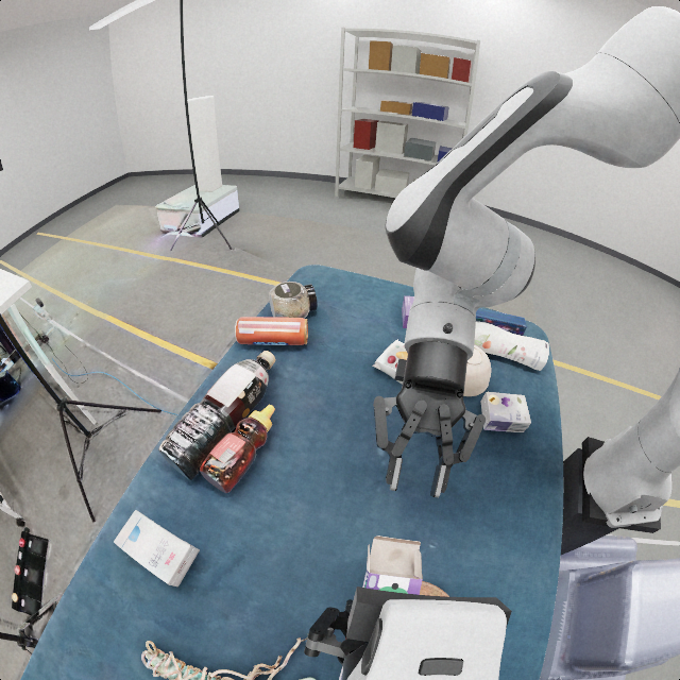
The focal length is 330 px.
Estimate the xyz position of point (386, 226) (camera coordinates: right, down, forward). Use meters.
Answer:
(0.049, -0.120, 0.336)

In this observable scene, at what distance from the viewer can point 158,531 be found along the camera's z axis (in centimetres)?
35.6

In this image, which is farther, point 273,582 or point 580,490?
point 580,490

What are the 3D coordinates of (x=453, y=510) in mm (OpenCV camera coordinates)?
(173, 261, 440)

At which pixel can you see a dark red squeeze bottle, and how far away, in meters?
[228,462], 0.432 meters

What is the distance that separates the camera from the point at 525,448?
20.21 inches

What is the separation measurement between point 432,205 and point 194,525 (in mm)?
514

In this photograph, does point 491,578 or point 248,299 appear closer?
point 491,578

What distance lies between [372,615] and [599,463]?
20.77 inches

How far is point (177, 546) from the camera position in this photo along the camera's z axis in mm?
346

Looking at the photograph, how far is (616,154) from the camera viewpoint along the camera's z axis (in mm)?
179

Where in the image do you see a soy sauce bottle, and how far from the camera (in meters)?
[217,404], 0.490 meters

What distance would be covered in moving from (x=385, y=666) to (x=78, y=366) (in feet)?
6.796

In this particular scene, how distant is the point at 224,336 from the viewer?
1.711 m

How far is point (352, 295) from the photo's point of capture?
0.812 metres

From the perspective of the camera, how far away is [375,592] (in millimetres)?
152

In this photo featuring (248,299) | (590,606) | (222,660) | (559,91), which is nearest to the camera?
(559,91)

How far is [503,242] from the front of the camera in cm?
29.8

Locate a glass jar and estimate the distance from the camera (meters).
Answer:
(292, 299), 0.683 meters

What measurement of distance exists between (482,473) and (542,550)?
0.173 m
